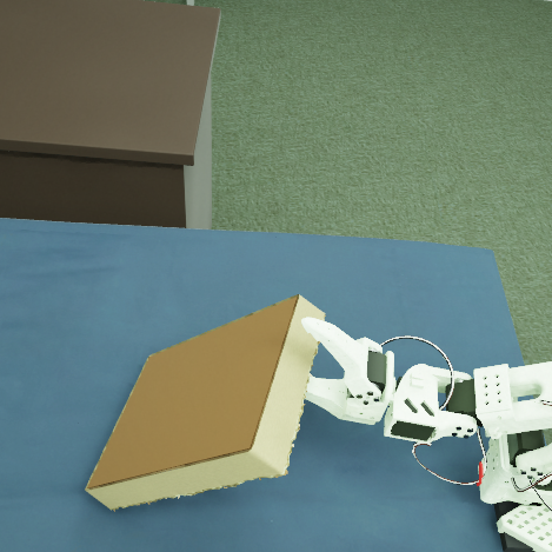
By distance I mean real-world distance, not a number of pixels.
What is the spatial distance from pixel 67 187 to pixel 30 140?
0.114 metres

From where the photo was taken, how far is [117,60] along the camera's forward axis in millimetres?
1290

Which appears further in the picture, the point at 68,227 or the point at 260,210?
the point at 260,210

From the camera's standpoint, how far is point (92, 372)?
74.7cm

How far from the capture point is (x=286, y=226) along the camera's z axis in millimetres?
2014

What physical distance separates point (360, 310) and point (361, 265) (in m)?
0.080

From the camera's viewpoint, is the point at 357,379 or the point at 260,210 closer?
the point at 357,379

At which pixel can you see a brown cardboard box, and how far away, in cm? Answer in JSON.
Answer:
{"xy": [208, 406], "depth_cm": 57.0}

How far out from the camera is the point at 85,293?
82.4 cm

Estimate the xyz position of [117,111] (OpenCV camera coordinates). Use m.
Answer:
(-0.277, -0.288, 1.178)

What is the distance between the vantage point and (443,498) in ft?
2.194

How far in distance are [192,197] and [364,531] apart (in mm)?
839

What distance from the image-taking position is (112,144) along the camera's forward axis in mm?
1113

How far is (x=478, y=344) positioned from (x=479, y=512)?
0.222 meters

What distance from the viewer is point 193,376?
62.7 centimetres

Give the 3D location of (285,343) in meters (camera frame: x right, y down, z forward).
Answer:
(0.008, 0.057, 0.557)

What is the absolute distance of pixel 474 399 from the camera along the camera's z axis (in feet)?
1.754

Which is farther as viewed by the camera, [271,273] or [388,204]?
[388,204]
